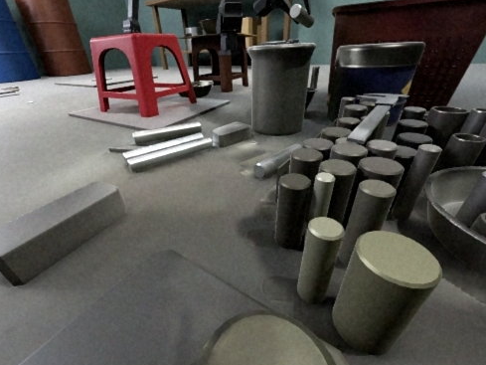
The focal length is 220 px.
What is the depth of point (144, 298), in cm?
17.5
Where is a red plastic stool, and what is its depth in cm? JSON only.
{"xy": [145, 96], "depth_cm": 77.4}
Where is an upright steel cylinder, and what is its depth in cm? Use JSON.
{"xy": [404, 272], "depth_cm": 13.3}
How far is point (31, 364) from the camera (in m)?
0.141
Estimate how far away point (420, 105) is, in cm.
73.7
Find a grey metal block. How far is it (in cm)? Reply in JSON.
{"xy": [95, 212], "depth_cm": 29.6}
